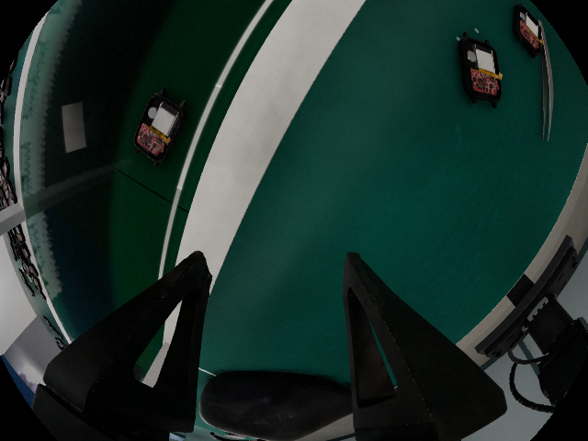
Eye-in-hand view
**Question:** Please tell me the depth of the spot at pixel [468, 286] as seen from the camera. Reply in plain English.
**Answer:** 16.8 cm, roughly.

**Question:** Please tell me the depth of the spot at pixel [434, 100] as seen from the camera. Reply in plain English.
**Answer:** 11.2 cm, roughly.

**Question:** Please tell me the depth of the spot at pixel [178, 206] as seen from the camera. Reply in plain English.
**Answer:** 16.2 cm, roughly.

**Question:** Please tell me the depth of the spot at pixel [383, 130] as seen from the camera. Reply in plain English.
**Answer:** 12.5 cm, roughly.

**Question:** Please tell me the depth of the spot at pixel [446, 211] as seen from the camera. Reply in plain English.
**Answer:** 14.2 cm, roughly.

**Question:** Please tell me the depth of the spot at pixel [372, 172] as seen from the camera. Reply in plain English.
**Answer:** 13.7 cm, roughly.

**Question:** Estimate depth: the spot at pixel [61, 280]. Reply in plain English.
**Answer:** Estimated at 25.0 cm.

**Question:** How far are the spot at pixel [468, 286] and the spot at pixel [434, 100] from each other? Reply in plain English.
**Answer:** It comes to 17.6 cm.

